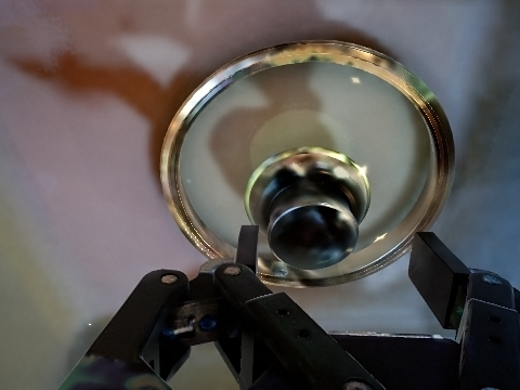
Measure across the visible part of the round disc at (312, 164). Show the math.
Actual span ≈ 15.1 cm
Endpoints: (160, 164), (455, 164)
Span in pixels = 455 − 160 = 295 px
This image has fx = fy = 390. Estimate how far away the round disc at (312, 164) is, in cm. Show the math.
Distance = focal length × actual span ÷ span in pixels = 390 × 15.1 ÷ 295 = 20.0 cm
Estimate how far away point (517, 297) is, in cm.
12.3
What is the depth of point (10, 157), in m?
0.214
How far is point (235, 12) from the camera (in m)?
0.175
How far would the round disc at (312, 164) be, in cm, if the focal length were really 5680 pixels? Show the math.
Distance = focal length × actual span ÷ span in pixels = 5680 × 15.1 ÷ 295 = 290.7 cm
